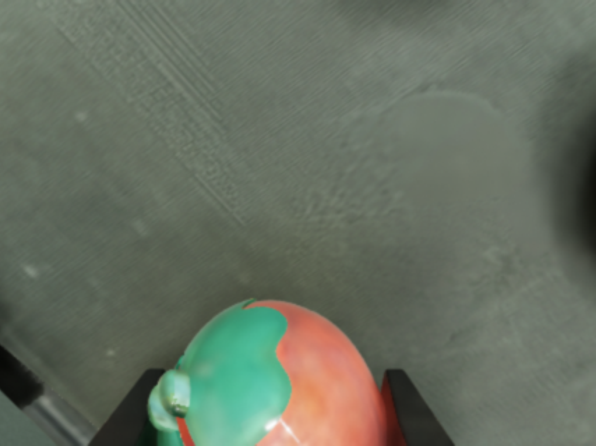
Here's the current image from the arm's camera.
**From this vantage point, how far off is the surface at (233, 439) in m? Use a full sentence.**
Along the camera's viewing axis, the surface at (233, 439) is 0.082m out.

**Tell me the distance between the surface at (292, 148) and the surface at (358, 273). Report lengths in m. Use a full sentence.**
The distance from the surface at (292, 148) to the surface at (358, 273) is 0.043m.

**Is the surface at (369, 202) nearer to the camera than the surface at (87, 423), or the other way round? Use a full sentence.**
Of the surface at (87, 423) and the surface at (369, 202), the shallower in depth is the surface at (369, 202).

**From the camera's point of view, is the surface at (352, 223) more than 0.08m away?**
yes

